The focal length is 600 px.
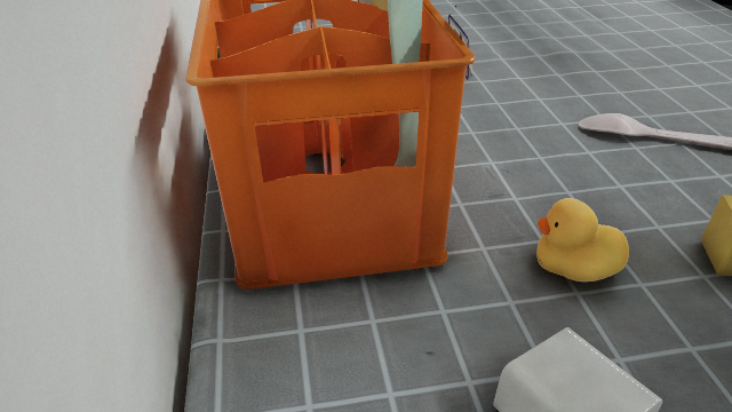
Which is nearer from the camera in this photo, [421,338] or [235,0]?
[421,338]

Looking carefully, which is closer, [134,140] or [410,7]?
[134,140]

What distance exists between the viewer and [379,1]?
384mm

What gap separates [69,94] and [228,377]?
6.20 inches

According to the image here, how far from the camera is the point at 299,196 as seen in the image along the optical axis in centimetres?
30.8

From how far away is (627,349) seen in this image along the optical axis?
30.3cm

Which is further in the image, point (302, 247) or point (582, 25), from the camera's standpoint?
point (582, 25)

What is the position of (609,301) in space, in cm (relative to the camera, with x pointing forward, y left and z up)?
(33.0, -13.4, -5.3)

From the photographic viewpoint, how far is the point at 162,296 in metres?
0.298

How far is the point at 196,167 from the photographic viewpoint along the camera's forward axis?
1.505 feet

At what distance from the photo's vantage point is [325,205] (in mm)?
314

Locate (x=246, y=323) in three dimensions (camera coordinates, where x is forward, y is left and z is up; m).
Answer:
(0.321, 0.064, -0.063)

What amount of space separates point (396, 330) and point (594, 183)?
0.200 metres

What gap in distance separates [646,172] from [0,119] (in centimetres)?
41.3

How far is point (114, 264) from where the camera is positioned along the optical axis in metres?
0.224

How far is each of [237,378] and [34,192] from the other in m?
0.161

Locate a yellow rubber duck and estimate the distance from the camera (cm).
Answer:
(577, 235), 32.7 cm

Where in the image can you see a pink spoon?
(630, 129)

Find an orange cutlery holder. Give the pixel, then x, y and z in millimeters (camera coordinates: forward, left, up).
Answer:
(281, 229), at (318, 45, -12)

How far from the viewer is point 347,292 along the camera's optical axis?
0.339m
